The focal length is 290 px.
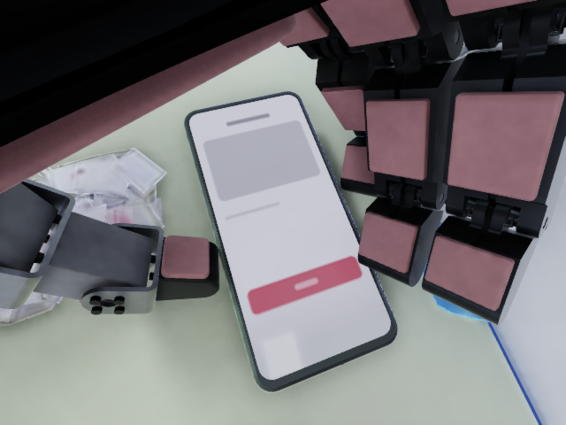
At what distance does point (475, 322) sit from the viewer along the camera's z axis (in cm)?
18.2

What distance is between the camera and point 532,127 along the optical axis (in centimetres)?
7.4

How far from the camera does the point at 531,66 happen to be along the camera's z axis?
0.240ft

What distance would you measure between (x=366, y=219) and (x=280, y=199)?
52 millimetres

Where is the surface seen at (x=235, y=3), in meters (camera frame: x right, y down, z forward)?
(-0.012, -0.053, 0.074)

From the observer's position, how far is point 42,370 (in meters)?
0.153

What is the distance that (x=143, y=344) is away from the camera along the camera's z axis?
0.161m

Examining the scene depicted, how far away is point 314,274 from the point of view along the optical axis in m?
0.153

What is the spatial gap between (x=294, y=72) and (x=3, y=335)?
250mm

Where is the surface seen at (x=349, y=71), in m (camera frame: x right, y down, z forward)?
(0.029, -0.061, 0.126)

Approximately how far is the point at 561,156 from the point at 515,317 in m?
0.128

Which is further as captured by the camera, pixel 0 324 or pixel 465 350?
pixel 465 350

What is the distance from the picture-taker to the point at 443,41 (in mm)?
88

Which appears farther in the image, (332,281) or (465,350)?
(465,350)

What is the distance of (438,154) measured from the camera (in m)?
0.106

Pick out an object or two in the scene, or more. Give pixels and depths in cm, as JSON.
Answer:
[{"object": "smartphone", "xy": [283, 266], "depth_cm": 15.3}]

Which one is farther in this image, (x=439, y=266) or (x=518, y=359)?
(x=518, y=359)

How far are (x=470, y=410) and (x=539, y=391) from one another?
3.8cm
